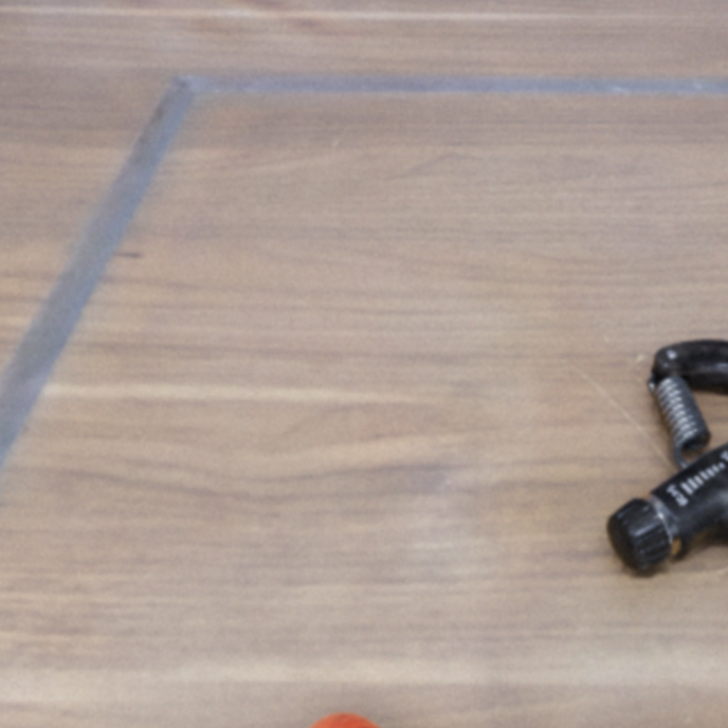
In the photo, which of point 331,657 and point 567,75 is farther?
point 567,75

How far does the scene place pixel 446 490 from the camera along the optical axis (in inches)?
10.86

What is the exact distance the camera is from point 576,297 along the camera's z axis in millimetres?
334

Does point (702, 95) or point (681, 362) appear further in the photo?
point (702, 95)

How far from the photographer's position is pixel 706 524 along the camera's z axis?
0.778ft

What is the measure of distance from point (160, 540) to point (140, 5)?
0.438m

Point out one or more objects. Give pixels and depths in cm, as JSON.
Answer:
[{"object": "black hand grip trainer", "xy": [722, 484], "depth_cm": 24.1}]

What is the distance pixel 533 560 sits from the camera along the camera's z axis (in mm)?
254

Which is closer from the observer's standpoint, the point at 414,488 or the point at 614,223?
the point at 414,488

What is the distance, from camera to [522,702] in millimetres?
225

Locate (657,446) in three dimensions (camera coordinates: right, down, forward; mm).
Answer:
(110, 31, 278)

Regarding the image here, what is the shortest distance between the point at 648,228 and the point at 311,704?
26.0cm

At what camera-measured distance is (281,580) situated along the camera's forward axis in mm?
261

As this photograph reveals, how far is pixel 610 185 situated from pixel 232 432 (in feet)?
0.750

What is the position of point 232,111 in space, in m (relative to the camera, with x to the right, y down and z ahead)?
(-0.074, -0.148, 0.463)

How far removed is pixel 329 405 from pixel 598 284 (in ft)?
0.438

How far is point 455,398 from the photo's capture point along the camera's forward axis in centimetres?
30.3

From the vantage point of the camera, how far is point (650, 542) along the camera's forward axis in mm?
233
